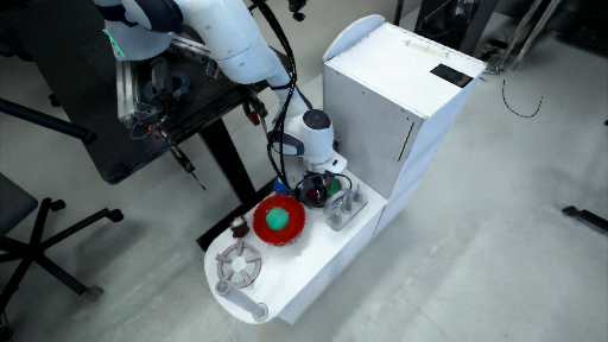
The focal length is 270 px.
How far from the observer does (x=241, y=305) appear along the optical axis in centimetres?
52.4

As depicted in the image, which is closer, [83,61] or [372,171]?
[372,171]

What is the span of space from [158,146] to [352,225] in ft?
1.936

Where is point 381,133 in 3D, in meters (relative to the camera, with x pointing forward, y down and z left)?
(0.688, -0.097, -0.201)

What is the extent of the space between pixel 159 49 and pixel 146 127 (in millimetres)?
255

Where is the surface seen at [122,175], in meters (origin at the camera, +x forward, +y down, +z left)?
(0.627, 0.010, 0.427)

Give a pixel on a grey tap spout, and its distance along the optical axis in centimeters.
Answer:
[349,198], 77.2 centimeters

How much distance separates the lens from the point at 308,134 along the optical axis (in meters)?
0.654

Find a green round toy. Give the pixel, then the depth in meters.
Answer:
[278, 216], 0.783 meters

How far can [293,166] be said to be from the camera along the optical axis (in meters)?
0.786

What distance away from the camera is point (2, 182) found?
98.7 cm

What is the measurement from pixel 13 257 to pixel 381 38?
1742mm

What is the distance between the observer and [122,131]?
0.701m

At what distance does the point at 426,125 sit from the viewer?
23.92 inches

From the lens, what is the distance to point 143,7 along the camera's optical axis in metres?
0.454

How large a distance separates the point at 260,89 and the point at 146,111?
310 mm

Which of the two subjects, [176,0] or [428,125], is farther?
[428,125]

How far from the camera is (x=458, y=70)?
63.6 centimetres

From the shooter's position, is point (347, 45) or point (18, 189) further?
point (18, 189)
